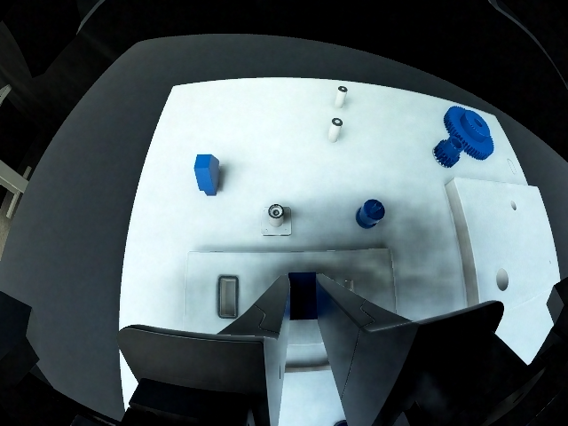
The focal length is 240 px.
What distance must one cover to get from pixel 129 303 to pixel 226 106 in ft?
0.538

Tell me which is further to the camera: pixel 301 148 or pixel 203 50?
pixel 203 50

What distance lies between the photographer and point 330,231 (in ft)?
0.457

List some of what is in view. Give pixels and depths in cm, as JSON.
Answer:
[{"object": "small blue cylinder", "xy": [369, 209], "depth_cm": 13.0}, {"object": "small blue block", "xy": [206, 180], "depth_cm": 13.0}, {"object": "table", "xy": [21, 185], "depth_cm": 62.3}]

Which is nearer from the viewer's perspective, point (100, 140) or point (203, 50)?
point (100, 140)

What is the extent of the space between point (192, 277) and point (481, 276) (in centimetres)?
18.2

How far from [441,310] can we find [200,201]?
0.173 meters

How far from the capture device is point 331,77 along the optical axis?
20.5 cm

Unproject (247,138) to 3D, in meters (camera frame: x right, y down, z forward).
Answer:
(-0.027, -0.054, 0.164)

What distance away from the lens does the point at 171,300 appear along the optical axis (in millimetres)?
121

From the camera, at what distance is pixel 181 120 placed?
171 millimetres

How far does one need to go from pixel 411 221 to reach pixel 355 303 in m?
0.099

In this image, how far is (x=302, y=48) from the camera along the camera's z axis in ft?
0.744

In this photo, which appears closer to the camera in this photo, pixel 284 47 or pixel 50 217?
pixel 50 217

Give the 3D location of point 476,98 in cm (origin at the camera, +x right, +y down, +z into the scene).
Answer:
(26.2, -15.5, 21.9)

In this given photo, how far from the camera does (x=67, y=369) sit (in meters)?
0.097

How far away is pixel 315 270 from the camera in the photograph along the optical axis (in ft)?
0.400

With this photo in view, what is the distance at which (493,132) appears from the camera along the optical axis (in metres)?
0.187
